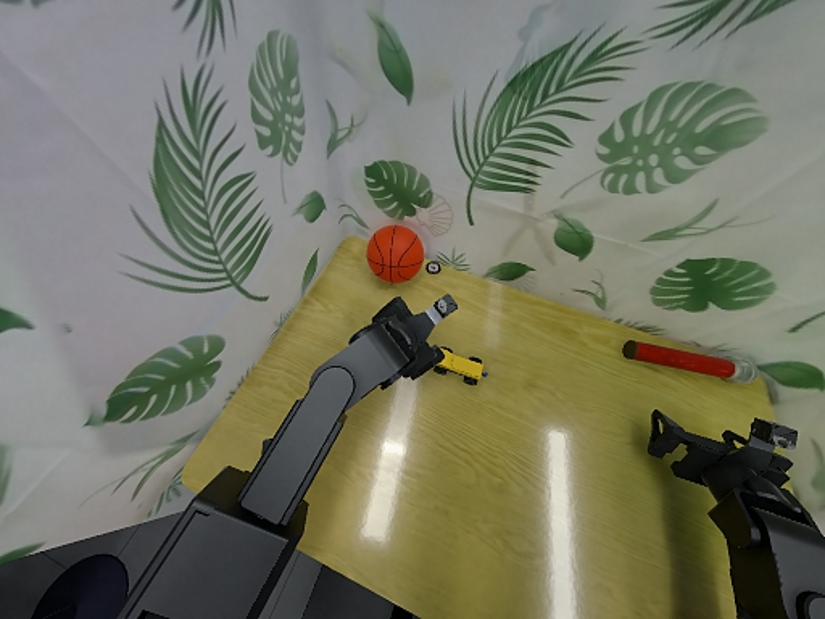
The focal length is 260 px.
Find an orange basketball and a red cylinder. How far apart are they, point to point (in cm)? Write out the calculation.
Orange basketball: pixel (384, 258), depth ≈ 53.7 cm
Red cylinder: pixel (674, 358), depth ≈ 52.9 cm
Offset across the image ≈ 62.1 cm
Depth offset = 53.7 − 52.9 = 0.8 cm
Total distance = √(offset across the image² + depth offset²) = √(62.1² + 0.8²) = 62.1 cm
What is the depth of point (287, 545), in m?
0.245
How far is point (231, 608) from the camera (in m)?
0.220
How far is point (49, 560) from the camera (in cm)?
93.7
